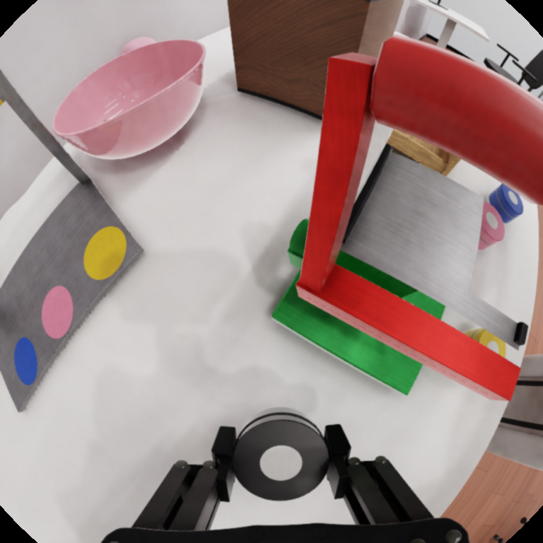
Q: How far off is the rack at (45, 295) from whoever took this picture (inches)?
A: roughly 5.9 inches
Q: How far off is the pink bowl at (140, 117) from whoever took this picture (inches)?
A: roughly 5.0 inches
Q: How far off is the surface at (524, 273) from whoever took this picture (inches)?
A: roughly 6.4 inches
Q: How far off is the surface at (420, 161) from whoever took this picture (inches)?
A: roughly 7.1 inches
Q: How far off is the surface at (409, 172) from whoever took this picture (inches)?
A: roughly 3.7 inches
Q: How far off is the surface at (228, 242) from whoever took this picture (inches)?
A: roughly 6.7 inches
